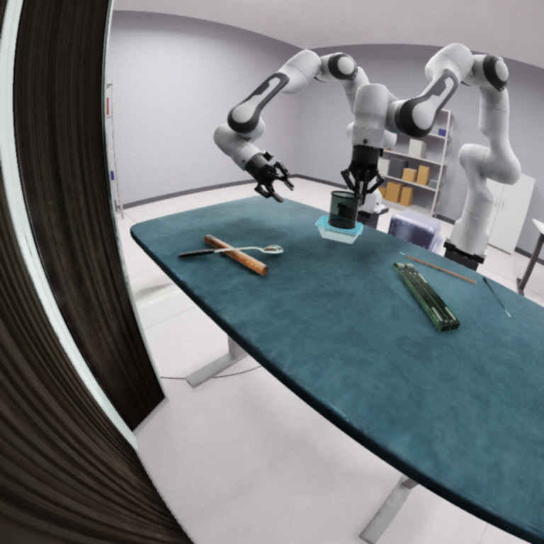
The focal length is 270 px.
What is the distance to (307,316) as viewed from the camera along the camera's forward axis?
49.3 cm

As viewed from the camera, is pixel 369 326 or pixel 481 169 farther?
pixel 481 169

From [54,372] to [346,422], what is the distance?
498 millimetres

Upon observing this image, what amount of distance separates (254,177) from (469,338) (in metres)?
0.777

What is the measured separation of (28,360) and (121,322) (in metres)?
0.497

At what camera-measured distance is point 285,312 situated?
19.74 inches

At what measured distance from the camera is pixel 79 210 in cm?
51.9

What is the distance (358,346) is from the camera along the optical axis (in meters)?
0.427

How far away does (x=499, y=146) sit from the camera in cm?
56.9

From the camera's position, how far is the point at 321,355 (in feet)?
1.340

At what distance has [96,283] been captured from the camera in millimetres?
618

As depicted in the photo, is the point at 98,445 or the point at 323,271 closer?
the point at 98,445

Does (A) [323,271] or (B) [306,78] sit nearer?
(A) [323,271]

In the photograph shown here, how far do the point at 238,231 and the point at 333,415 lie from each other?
63.8cm

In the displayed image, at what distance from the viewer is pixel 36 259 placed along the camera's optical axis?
0.424 meters

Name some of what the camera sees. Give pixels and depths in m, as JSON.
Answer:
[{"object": "dark translucent cup", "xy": [348, 205], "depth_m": 0.702}, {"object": "silver utensil", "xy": [273, 250], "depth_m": 0.658}, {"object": "clear plastic container", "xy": [333, 236], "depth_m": 0.800}, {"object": "long dark flat slab", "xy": [437, 307], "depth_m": 0.500}, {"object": "wooden rolling pin", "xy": [251, 263], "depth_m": 0.619}]

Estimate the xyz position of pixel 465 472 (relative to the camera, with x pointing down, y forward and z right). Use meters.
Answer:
(0.258, 0.210, 0.250)

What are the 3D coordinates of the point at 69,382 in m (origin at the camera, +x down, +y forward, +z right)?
(0.234, 0.419, -0.431)
